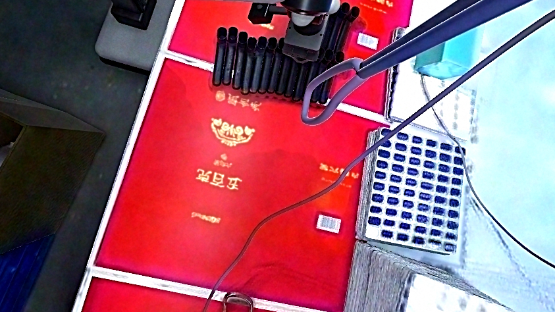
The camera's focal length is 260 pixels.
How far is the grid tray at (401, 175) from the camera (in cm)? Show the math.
Actual size ≈ 26.6 cm
Edge pixels: (408, 246), (424, 137)
Size in the image = √((424 - 408)² + (246 - 137)²) = 110 px
Distance from the camera = focal length · actual size / size in the image = 260 · 26.6 / 110 = 62.9 cm
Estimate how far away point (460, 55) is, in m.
0.631
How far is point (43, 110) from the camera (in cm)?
104.8
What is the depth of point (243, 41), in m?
0.664
